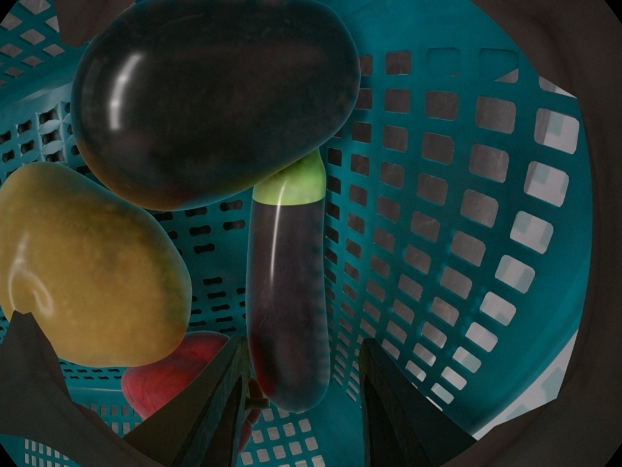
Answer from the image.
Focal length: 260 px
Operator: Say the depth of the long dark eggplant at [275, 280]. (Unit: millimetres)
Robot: 87
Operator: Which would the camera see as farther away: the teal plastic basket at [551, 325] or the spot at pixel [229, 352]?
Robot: spot at pixel [229, 352]
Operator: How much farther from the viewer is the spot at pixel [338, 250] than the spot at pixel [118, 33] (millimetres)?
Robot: 76
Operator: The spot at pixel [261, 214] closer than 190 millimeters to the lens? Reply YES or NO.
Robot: YES
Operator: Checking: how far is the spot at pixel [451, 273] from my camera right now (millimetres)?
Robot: 189
